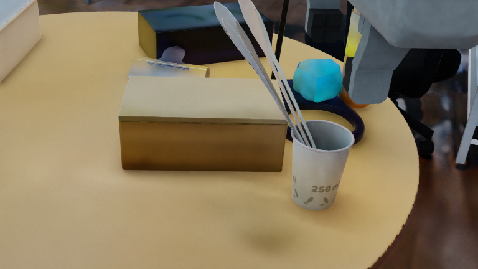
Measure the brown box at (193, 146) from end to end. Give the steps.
Physical size ~ 22.6 cm
Endpoints: (120, 145), (285, 148)
Size in pixels = sqrt((285 - 120)**2 + (148 - 145)**2) = 165 px
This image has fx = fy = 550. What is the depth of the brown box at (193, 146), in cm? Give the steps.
Depth = focal length * physical size / size in pixels = 550 * 22.6 / 165 = 75.3 cm
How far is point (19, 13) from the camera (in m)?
1.033
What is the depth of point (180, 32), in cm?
104.0
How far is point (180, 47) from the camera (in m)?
1.054
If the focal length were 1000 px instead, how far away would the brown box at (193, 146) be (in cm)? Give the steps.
Depth = focal length * physical size / size in pixels = 1000 * 22.6 / 165 = 137.0 cm
